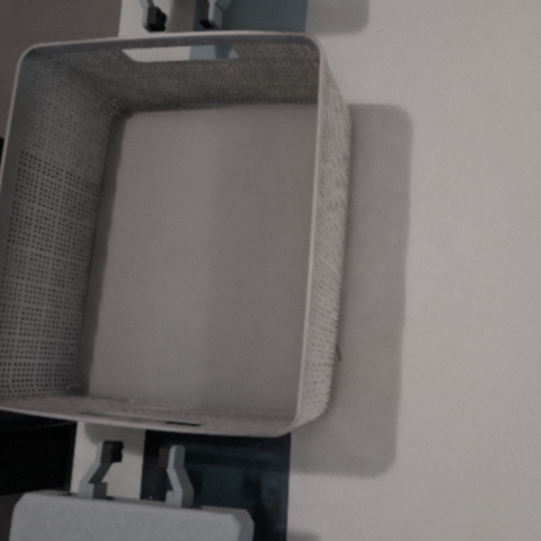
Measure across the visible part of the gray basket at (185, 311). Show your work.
Physical size: about 34.8 cm
Opposite edges: (145, 429), (181, 32)
Apparent size = sqrt((181 - 145)^2 + (429 - 32)^2) = 399 px
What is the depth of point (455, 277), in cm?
68.8
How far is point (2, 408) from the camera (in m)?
0.627
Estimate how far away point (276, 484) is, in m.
0.692
